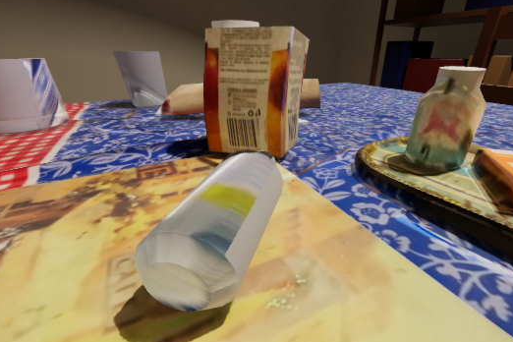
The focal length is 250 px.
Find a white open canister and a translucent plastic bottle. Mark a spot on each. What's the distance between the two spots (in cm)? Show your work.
White open canister: at (5, 97), depth ≈ 29.5 cm
Translucent plastic bottle: at (225, 225), depth ≈ 8.5 cm
Offset in the image plane ≈ 34.1 cm
Depth offset = 29.5 − 8.5 = 21.0 cm
Total distance = √(offset in the image plane² + depth offset²) = √(34.1² + 21.0²) = 40.0 cm
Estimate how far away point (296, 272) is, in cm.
11.1
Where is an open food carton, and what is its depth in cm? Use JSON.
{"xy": [263, 95], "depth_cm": 20.2}
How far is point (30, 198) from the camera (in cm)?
16.8
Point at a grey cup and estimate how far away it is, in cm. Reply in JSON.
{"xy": [134, 67], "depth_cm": 41.6}
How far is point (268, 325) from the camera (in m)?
0.089
